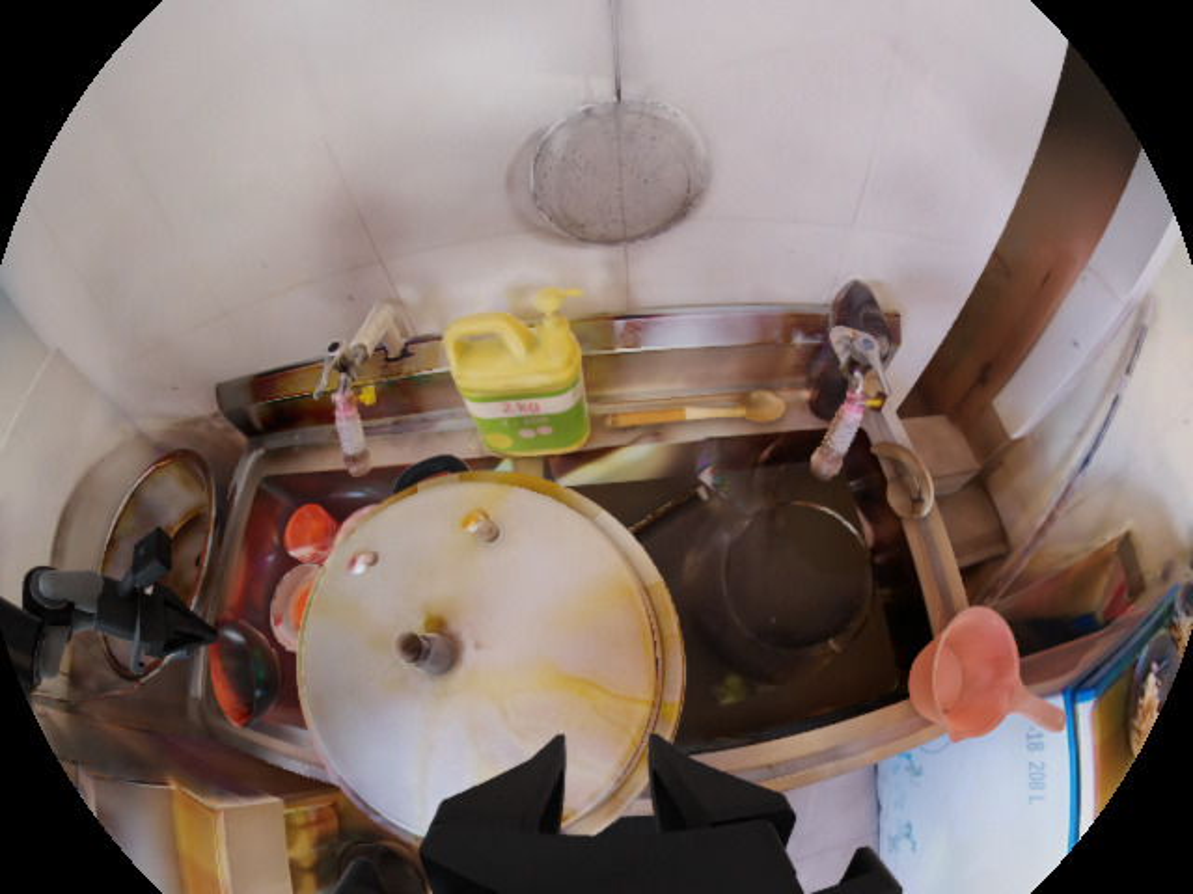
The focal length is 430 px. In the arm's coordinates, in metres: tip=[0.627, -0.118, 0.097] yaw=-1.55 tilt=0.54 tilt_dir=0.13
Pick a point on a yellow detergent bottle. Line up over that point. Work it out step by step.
Yellow detergent bottle: pixel (543, 403)
Where the gripper would land: (615, 725)
Error right in the picture ≈ -0.079 m
Error up in the picture ≈ 0.335 m
Picture right, in the arm's axes = (cos(yaw), sin(yaw)) = (cos(-1.55), sin(-1.55)) = (0.021, -1.000)
Picture up, in the arm's axes = (-sin(yaw), cos(yaw)) = (1.000, 0.021)
Move = error right * picture right + error up * picture up = -0.079 * (0.021, -1.000) + 0.335 * (1.000, 0.021) = (0.333, 0.086) m
Goal = tip + move = (0.627, -0.118) + (0.333, 0.086) = (0.960, -0.032) m
Length of the move = sqrt(0.333^2 + 0.086^2) = 0.344 m
Lined up to begin with (within 0.02 m)? 0.344 >= 0.02, so no
